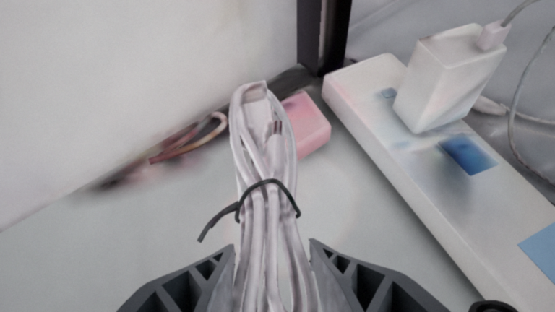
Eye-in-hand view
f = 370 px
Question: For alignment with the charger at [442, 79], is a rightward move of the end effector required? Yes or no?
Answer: yes

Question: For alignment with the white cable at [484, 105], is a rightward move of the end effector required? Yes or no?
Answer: yes

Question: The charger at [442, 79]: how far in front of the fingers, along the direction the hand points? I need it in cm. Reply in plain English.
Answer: The remaining forward travel before the fingers are even with the charger at [442, 79] is 9.7 cm.

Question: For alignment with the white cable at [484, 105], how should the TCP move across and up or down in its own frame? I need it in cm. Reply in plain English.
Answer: In the end effector's frame, pointing the fingers straight at the white cable at [484, 105] calls for a shift of 17.1 cm right and 3.8 cm up.

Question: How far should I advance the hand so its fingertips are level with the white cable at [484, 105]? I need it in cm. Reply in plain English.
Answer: Moving straight along its axis, the tool tip reaches the level of the white cable at [484, 105] after 17.2 cm.

